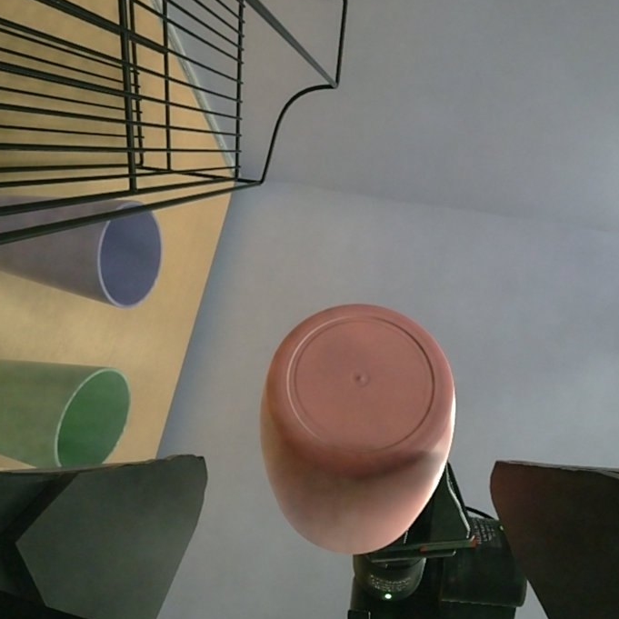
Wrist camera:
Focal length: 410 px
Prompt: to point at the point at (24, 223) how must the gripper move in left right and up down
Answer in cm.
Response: left: 23.7 / up: 1.4

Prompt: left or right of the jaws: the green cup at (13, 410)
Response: left

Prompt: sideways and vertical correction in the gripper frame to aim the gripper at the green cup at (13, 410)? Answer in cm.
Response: left: 23.5 / down: 10.1

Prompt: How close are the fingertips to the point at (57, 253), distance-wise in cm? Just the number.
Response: 29.2

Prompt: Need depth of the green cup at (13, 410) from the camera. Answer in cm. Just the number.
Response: 29.0

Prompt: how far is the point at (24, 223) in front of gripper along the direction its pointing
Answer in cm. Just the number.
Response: 21.9

